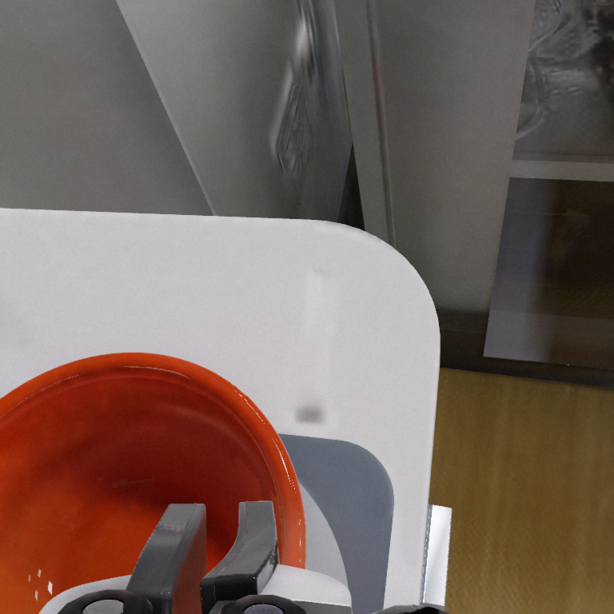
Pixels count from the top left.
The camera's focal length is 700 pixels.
Q: How much further along its pointing direction must the tool tip go to reach the level of the spot at 114,438, in mm?
A: About 94 mm.
Q: Distance from the jaw tips to the spot at 121,488 along the approach axis, in mm?
A: 99 mm more.
Q: Relative to my gripper, is the spot at 114,438 on the left or the right?
A: I'm going with left.
Q: Along the approach axis only, how far from the fingertips to the spot at 209,412, in mm?
A: It's 77 mm.
Q: What's the left-right separation from the fingertips to the spot at 121,488, in mm?
A: 46 mm left, roughly.
Q: Say the move that gets the fingers lined up with the spot at 209,412. Give it in mm.
A: Shift 13 mm left and 11 mm up.
